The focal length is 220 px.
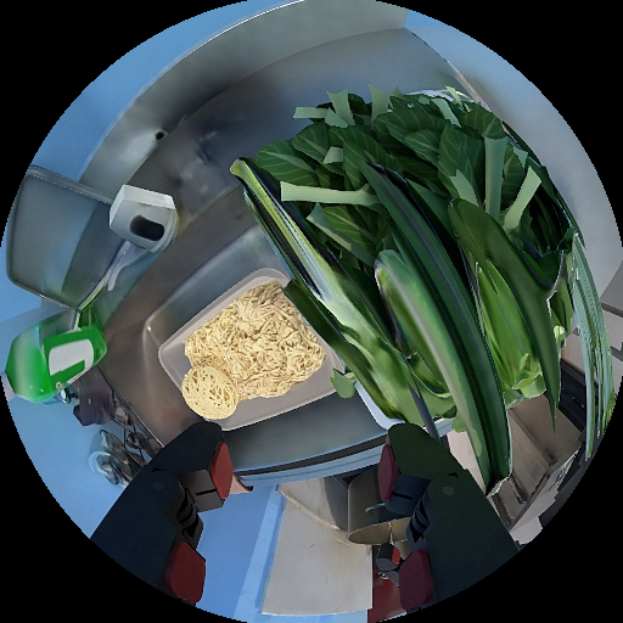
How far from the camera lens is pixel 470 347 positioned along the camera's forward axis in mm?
89

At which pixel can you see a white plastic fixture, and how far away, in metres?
(128, 219), 0.176 metres

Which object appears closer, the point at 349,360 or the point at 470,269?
the point at 470,269

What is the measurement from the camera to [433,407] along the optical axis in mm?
155

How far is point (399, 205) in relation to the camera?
0.344 ft

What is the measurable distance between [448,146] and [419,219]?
0.061 m

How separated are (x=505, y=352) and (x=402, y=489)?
3.80 inches

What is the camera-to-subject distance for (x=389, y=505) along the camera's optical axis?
8.5 centimetres

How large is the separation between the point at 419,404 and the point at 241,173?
10.53 inches

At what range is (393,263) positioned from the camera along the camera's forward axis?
0.389 ft

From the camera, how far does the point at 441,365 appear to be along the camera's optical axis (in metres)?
0.101

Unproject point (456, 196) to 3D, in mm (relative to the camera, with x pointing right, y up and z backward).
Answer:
(83, 65, -93)

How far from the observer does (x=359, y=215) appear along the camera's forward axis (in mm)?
139

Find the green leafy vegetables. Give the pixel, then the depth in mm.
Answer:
(438, 213), 87 mm

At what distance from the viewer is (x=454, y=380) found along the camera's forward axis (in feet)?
0.323

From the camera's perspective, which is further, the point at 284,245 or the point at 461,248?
the point at 284,245

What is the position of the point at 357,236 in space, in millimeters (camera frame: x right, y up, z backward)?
(29, 48, -134)

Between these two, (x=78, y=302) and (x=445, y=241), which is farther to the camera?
(x=78, y=302)

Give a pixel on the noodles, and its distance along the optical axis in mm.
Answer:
(222, 400), 423 mm

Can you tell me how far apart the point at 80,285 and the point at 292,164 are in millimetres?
448
